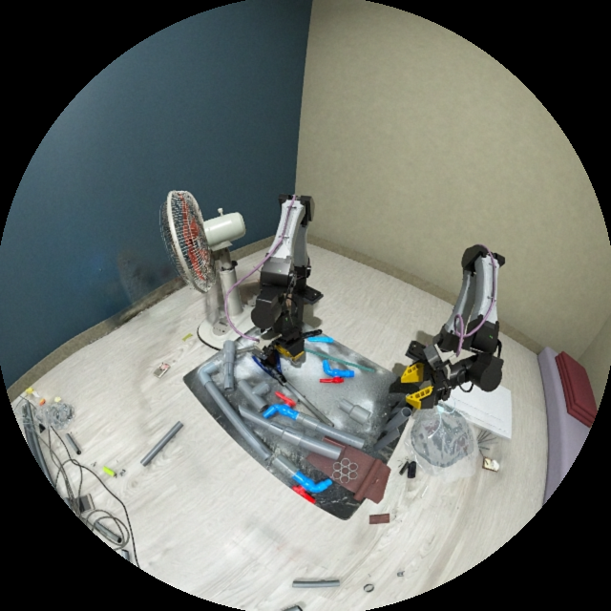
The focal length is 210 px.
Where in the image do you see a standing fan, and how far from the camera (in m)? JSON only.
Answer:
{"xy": [218, 229], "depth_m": 0.740}

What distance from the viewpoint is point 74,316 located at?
2.392 ft

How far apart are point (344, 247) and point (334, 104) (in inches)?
52.00

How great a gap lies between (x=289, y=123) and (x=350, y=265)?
140.6cm

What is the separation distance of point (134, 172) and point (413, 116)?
1800mm

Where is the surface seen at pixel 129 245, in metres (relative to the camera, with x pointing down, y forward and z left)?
(-0.342, 0.905, 1.011)

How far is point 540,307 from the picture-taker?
0.923m

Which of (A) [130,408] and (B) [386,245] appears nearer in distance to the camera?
(A) [130,408]

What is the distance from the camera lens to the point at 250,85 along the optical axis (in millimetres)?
917

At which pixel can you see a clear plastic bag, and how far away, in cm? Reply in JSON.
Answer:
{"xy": [437, 450], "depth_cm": 57.0}

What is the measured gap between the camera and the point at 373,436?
47.0 centimetres

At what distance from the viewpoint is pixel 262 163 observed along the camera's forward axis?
1435 millimetres

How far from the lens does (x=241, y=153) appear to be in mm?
1239

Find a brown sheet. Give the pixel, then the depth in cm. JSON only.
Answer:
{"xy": [326, 462], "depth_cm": 41.4}

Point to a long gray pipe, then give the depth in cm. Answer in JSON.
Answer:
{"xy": [288, 434], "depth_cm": 43.5}

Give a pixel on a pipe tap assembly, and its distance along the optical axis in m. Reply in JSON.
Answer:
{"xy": [290, 412], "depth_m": 0.493}

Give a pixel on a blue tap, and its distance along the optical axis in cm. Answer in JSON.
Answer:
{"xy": [305, 481], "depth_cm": 35.5}

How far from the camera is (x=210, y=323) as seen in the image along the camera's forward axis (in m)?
1.082

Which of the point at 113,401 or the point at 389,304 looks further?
the point at 389,304

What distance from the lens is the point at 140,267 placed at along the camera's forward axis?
1.028 m

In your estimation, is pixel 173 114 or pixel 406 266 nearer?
pixel 173 114

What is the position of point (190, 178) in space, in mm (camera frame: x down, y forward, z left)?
(-804, 1051, 726)

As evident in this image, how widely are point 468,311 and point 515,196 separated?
1200 millimetres
